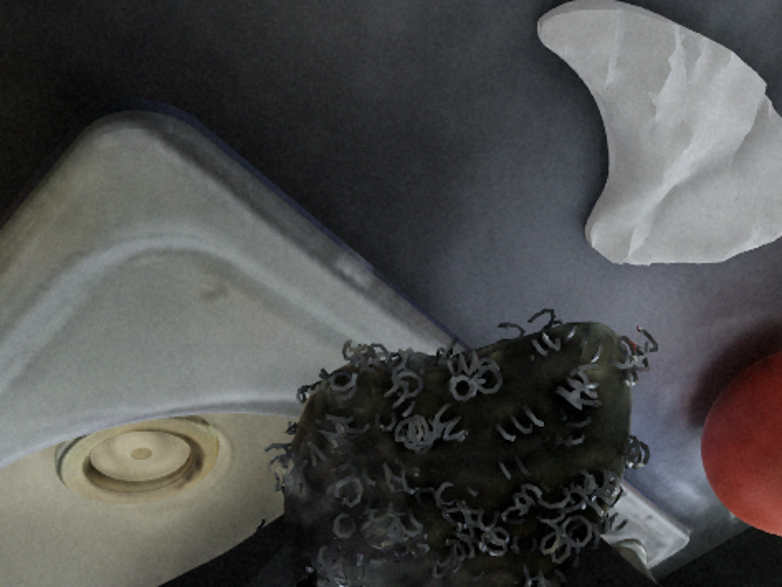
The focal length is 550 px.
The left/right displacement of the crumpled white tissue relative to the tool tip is 5.8 centimeters to the right.
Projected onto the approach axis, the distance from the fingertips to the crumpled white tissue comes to 4.9 centimeters.
